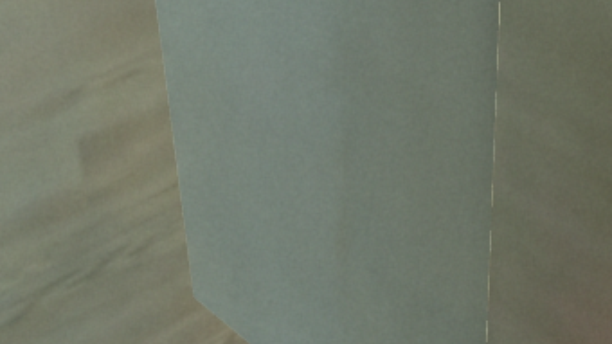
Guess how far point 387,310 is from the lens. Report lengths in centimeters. That's 19.7 centimeters.
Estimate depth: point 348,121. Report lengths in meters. It's roughly 0.184 meters from the lens.
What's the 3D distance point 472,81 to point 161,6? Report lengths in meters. Estimated: 0.075 meters.
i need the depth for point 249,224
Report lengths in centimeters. Its depth is about 22.2 centimeters.
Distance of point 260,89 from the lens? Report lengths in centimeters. It's about 20.0 centimeters away.
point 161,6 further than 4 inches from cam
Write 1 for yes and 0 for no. 1
